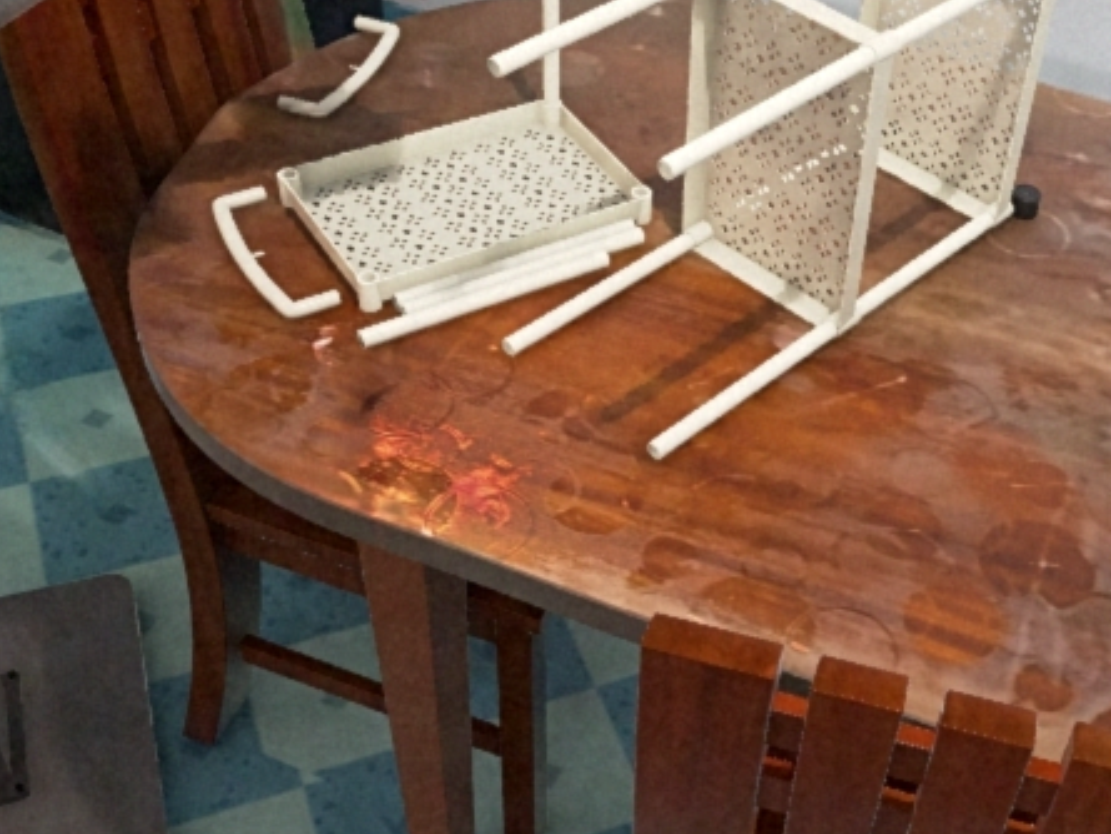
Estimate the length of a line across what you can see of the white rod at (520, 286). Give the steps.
Real size ≈ 24.6 cm
Edges: (359, 340), (608, 257)
Size in pixels = √((608 - 359)² + (340 - 257)²) = 262 px
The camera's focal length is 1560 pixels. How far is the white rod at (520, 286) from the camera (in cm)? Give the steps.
Distance = focal length · real size / size in pixels = 1560 · 24.6 / 262 = 146.5 cm
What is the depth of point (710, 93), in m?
1.417
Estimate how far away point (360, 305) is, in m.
1.400
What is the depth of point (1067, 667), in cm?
118.0
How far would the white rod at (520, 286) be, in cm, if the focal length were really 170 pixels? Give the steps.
Distance = focal length · real size / size in pixels = 170 · 24.6 / 262 = 16.0 cm
